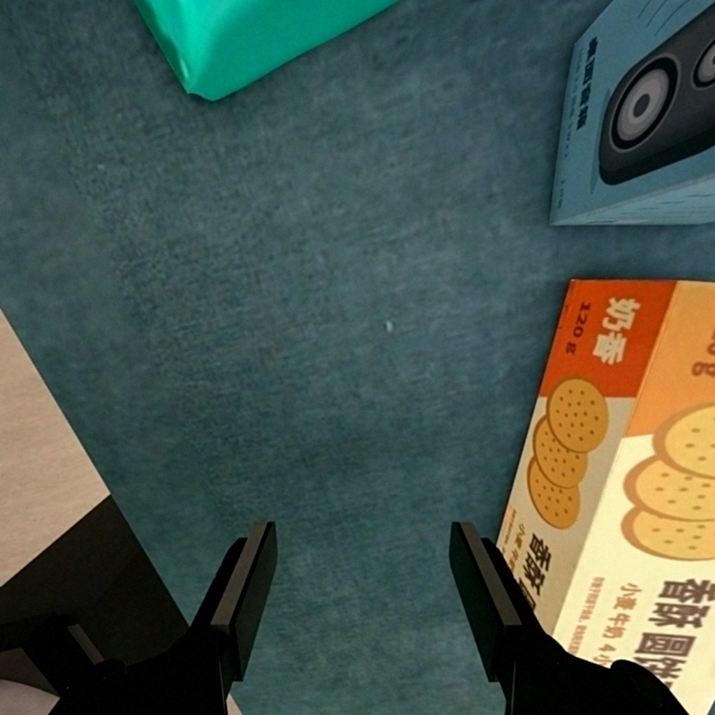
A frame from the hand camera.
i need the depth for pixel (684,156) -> 80 mm
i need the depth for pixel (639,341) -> 107 mm
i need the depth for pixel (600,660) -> 138 mm
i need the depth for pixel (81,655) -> 207 mm
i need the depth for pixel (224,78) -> 118 mm
